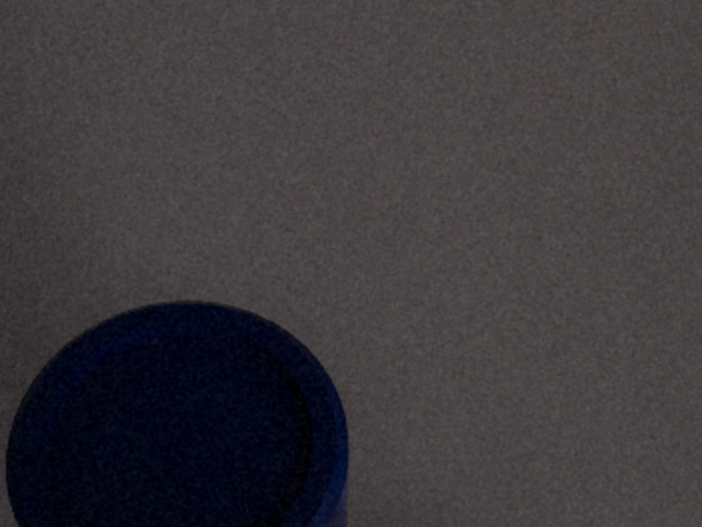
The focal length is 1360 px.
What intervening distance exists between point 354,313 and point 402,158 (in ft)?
0.07

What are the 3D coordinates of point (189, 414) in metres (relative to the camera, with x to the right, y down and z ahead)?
(-0.008, 0.007, 0.067)

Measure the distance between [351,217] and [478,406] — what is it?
0.080 ft

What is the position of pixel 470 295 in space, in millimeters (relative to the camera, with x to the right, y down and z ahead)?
(12, 3, 134)

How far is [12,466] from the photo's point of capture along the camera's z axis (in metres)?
0.06

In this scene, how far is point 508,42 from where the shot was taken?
15.3cm

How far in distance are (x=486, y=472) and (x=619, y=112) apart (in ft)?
0.15

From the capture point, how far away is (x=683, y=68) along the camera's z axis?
15.1 cm

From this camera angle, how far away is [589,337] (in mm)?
132

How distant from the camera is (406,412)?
12.7cm

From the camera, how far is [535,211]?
140 mm

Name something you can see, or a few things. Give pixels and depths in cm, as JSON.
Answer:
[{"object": "blue cylinder", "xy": [172, 482], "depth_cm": 6.5}]

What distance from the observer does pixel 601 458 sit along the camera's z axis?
0.12 m

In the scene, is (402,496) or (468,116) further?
(468,116)

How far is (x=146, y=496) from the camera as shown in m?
0.06

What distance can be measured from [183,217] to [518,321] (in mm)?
35
